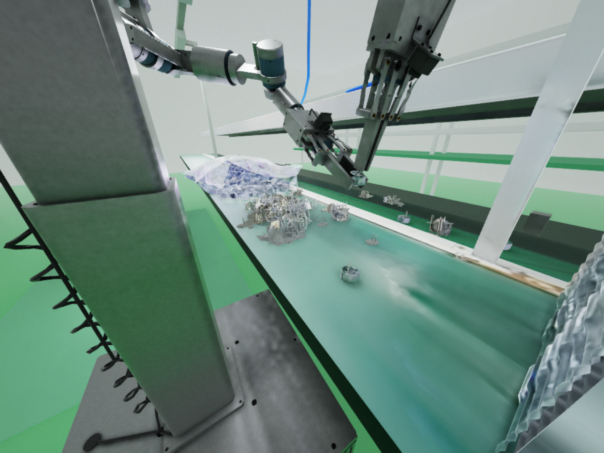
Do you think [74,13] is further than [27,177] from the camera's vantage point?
No

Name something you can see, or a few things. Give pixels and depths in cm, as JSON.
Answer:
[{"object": "blue hose", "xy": [308, 68], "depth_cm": 57.1}]

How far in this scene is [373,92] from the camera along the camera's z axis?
266mm

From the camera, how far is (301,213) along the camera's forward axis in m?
0.463

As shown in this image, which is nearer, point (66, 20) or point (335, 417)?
point (66, 20)

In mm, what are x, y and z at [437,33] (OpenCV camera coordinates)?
(165, -234, 228)

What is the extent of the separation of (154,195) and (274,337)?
596 mm

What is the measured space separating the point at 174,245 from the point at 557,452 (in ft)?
1.243

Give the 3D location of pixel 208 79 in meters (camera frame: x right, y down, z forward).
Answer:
(-0.246, -0.386, 0.495)

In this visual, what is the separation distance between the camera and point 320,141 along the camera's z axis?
1.203ft

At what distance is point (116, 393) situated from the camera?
51.0 centimetres

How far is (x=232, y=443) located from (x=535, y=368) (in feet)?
1.902

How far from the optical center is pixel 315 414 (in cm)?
46.7

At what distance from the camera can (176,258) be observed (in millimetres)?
289

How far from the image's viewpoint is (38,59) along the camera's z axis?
17.4cm

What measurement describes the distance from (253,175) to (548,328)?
38.20 inches

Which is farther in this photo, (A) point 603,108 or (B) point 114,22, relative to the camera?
(A) point 603,108

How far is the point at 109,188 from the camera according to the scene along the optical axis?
0.752 ft
